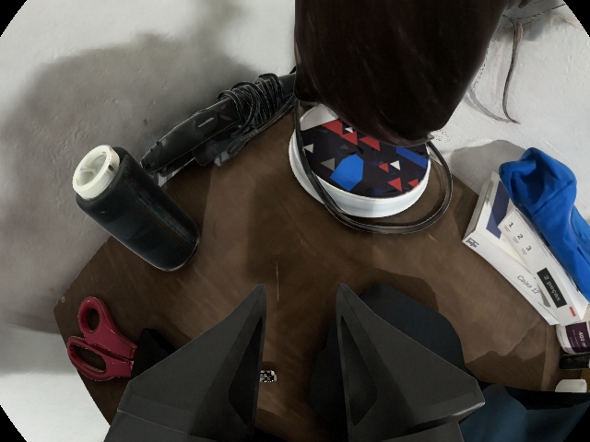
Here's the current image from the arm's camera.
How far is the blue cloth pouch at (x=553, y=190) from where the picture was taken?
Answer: 103mm
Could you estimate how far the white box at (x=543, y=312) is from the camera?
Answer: 145mm
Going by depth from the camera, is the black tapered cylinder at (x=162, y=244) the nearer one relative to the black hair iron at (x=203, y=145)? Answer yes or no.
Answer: yes
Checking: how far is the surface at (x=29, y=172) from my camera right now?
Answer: 113mm
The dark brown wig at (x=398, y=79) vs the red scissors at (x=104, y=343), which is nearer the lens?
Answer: the dark brown wig
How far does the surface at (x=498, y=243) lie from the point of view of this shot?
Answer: 161mm
